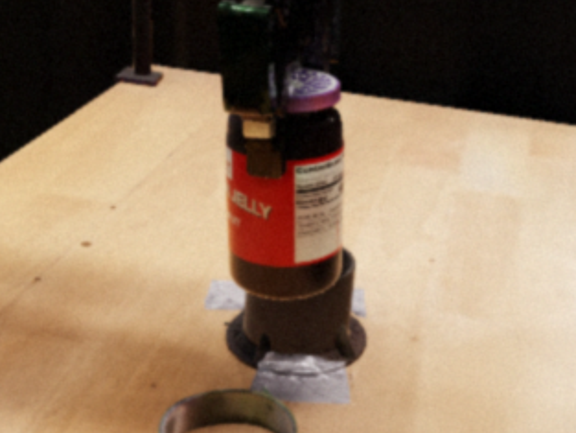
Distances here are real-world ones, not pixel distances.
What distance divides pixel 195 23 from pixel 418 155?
0.418 meters

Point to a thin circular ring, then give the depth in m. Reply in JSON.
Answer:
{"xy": [175, 424], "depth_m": 0.632}

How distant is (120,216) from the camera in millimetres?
935

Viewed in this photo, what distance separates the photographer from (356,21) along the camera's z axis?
51.84 inches

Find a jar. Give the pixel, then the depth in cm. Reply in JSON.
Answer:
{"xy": [297, 223], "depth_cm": 59.4}

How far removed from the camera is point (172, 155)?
3.536 ft

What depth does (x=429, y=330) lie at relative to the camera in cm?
76.8

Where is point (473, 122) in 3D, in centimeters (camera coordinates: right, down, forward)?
(23.6, -12.0, 123.5)

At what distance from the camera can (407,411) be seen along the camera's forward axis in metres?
0.670

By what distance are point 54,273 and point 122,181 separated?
7.71 inches

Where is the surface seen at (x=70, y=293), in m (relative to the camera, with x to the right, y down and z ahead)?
(-0.166, 0.061, 0.803)

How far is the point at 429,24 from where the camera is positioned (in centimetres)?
129.8

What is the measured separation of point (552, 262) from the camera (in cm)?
88.5

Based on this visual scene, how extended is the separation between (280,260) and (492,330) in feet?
0.801

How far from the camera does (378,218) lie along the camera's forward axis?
95.7 centimetres
